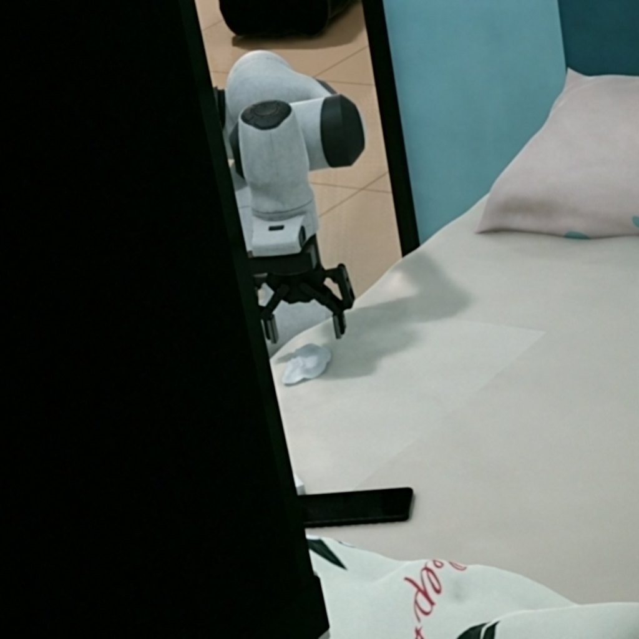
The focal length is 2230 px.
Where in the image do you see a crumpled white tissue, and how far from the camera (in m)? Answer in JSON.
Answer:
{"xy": [304, 358], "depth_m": 3.076}

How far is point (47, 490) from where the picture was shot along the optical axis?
143.5cm

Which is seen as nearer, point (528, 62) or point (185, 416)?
point (185, 416)

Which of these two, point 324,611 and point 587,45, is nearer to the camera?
point 324,611

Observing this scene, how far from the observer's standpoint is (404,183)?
4.185 meters

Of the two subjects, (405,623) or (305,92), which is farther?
(305,92)

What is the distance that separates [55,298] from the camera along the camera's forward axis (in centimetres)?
142.2

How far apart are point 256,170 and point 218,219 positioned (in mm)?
1394

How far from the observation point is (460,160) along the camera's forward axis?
411.0 cm

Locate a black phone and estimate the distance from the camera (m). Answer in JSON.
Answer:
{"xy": [322, 513], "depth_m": 2.658}

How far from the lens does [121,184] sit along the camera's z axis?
4.793ft

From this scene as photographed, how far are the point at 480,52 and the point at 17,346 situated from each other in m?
2.670

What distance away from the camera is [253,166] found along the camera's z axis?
2934mm

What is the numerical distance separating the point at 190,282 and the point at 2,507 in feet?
0.725

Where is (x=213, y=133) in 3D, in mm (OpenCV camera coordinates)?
(-76, -133, 1593)

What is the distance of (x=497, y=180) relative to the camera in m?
3.372

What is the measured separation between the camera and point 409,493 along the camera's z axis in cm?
267.0

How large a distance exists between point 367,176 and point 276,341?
198.5 cm

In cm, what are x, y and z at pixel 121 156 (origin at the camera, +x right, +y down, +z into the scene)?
(-12.9, -10.7, 145.8)
